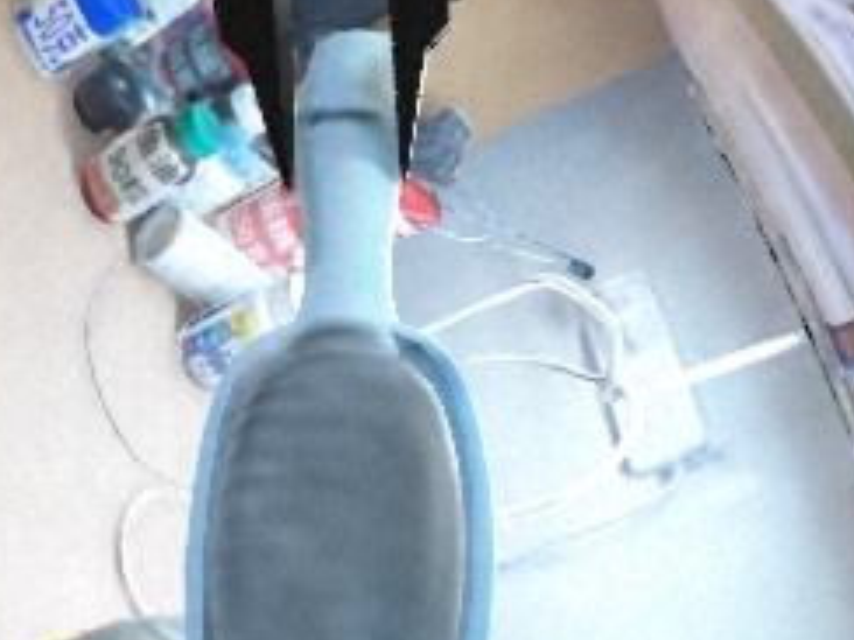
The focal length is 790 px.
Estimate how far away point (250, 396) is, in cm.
13.8
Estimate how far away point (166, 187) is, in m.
0.543
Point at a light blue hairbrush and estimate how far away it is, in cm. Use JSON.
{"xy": [292, 603], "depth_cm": 11.4}
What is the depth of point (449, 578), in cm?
11.9
